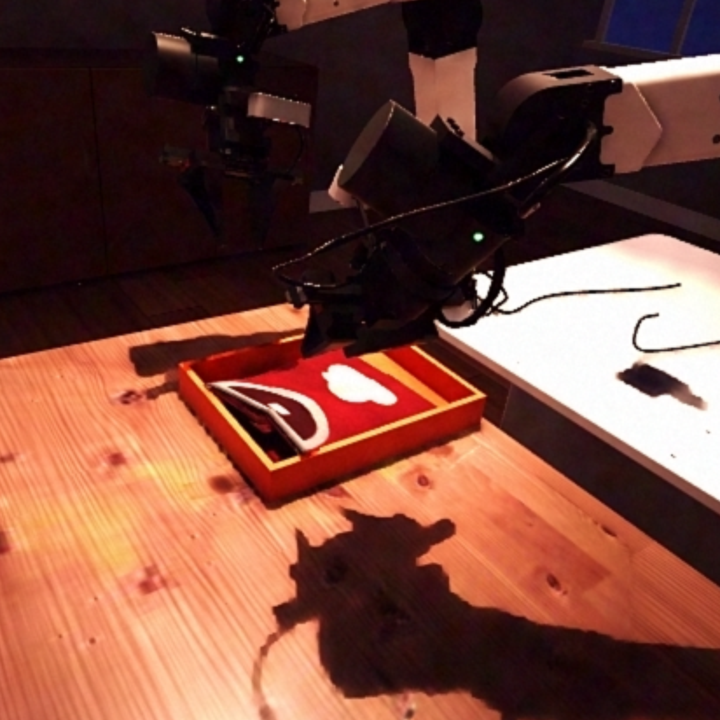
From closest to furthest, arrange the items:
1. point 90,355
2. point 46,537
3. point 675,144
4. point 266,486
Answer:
1. point 675,144
2. point 46,537
3. point 266,486
4. point 90,355

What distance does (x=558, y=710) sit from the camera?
48.9 cm

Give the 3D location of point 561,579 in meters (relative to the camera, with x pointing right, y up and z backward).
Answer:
(0.174, -0.190, -0.597)

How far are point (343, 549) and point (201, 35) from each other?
51.4 centimetres

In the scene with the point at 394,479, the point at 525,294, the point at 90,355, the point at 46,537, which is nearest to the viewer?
the point at 46,537

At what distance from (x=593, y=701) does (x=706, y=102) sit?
0.409m

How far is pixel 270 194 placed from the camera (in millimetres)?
728

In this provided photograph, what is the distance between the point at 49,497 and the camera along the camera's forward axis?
61.2 centimetres

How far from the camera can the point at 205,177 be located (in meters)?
0.676

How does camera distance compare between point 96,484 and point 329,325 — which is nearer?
point 329,325

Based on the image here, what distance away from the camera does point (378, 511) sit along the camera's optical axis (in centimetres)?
64.5

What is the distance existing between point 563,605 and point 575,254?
0.829 m

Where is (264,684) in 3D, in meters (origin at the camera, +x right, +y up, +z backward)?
(-0.067, -0.229, -0.479)

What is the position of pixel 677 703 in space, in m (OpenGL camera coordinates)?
(0.231, -0.250, -0.506)

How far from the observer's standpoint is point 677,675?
20.72 inches

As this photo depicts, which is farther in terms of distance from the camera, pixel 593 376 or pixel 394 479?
pixel 593 376

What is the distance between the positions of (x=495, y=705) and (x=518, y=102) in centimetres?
40.3

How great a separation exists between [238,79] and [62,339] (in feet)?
5.950

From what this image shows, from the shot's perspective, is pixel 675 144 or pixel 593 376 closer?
pixel 675 144

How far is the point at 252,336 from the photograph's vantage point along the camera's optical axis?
91.0cm

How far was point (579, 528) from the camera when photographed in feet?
2.150

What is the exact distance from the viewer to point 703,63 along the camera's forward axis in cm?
40.5

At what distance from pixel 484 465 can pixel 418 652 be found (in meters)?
0.249
